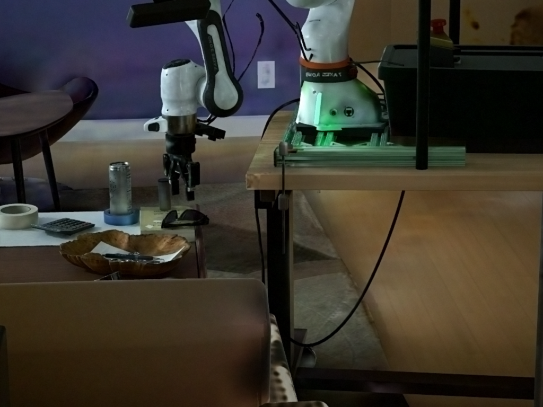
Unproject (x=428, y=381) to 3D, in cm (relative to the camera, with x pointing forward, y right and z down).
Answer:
(387.4, 38.5, 43.7)

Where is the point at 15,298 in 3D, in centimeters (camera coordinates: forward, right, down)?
(235.4, -38.2, 14.2)

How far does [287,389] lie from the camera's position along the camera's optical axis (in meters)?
2.76

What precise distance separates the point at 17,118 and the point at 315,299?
1.07 m

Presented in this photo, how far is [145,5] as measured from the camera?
10.463 ft

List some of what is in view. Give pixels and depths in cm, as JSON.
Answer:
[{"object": "silver can", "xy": [121, 196], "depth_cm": 412.7}, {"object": "small cylinder", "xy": [163, 197], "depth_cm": 412.8}, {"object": "brown wooden bowl", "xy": [158, 245], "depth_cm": 386.4}, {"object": "blue tape roll", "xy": [115, 221], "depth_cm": 412.4}]

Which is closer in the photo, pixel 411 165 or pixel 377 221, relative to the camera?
pixel 411 165

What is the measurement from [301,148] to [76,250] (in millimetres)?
657

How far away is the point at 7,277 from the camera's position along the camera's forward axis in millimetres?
3734

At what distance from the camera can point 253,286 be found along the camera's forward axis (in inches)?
94.38

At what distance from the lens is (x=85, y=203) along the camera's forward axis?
226.50 inches

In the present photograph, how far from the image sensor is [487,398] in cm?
406.8

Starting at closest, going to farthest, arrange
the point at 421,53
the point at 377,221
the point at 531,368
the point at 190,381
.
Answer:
the point at 190,381, the point at 421,53, the point at 531,368, the point at 377,221

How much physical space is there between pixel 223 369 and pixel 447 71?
135.9cm

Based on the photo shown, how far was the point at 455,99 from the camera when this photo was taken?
11.570 feet

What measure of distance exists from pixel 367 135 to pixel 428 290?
1332mm

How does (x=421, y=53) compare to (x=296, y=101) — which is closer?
(x=421, y=53)

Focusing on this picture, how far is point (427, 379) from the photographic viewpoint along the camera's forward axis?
388.7cm
